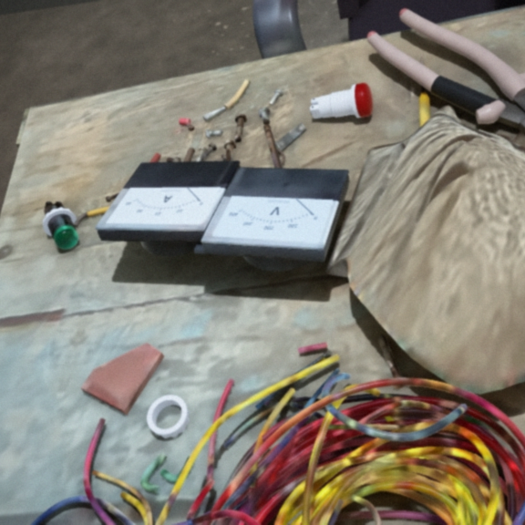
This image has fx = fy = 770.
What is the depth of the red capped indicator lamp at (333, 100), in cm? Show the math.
True span: about 5.2 cm
Edge pixels: (310, 101), (372, 100)
Span in pixels = sqrt((372 - 310)^2 + (101 - 100)^2) = 62 px
Depth = focal length * true span / span in pixels = 770 * 5.2 / 62 = 64.6 cm
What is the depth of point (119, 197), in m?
0.588
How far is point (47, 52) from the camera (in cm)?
214.2
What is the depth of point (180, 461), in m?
0.503
